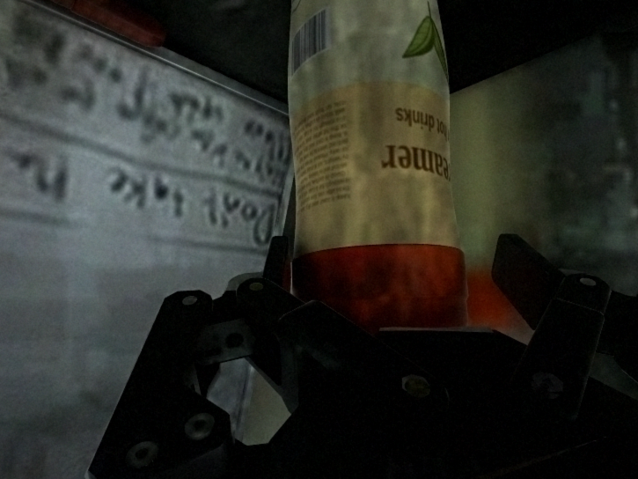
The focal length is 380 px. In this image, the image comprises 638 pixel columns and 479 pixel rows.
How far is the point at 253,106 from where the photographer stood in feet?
0.882

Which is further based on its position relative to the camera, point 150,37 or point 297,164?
point 150,37

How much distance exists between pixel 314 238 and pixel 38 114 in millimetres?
155

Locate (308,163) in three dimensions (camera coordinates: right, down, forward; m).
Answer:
(-0.004, -0.031, 0.153)

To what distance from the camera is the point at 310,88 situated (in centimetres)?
15.4

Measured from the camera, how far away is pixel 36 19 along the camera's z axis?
7.08 inches

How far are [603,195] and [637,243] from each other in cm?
2.3

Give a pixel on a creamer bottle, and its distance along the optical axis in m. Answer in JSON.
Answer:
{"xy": [374, 95], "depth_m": 0.142}

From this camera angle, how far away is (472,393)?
0.078 metres

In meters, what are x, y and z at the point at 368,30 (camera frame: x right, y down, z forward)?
(0.019, -0.081, 0.145)

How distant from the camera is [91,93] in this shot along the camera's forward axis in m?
0.200

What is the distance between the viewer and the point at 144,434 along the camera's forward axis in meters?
0.068

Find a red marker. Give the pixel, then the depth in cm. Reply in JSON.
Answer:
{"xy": [131, 21], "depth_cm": 19.1}

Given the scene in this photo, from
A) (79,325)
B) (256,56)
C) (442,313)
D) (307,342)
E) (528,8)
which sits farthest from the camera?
(256,56)

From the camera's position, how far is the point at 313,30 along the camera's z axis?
15.6 cm

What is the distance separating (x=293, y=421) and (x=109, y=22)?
0.207 metres

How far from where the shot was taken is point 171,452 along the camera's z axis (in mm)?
65

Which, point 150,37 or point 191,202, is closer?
point 150,37

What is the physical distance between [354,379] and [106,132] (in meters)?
0.200
